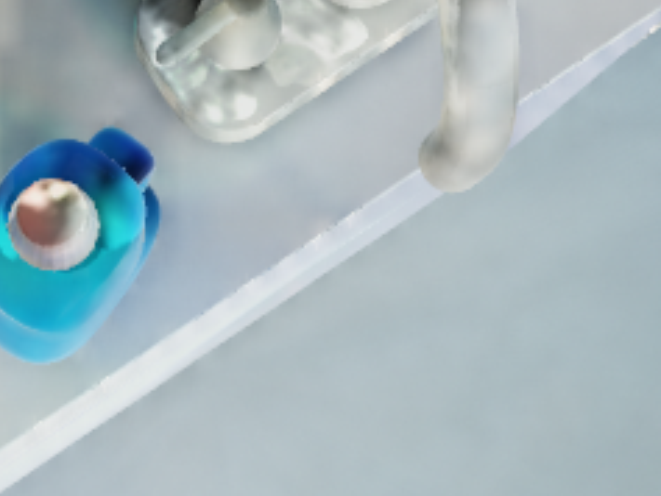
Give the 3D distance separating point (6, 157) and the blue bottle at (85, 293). My estimate is 11.4 centimeters.
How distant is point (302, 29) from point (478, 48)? roughly 15.2 centimeters
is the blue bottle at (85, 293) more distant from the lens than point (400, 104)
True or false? False
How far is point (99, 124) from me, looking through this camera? It's about 61.6 centimeters away.
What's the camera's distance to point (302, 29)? Its depth is about 61.3 centimeters.
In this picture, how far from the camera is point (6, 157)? About 61.1 centimeters.
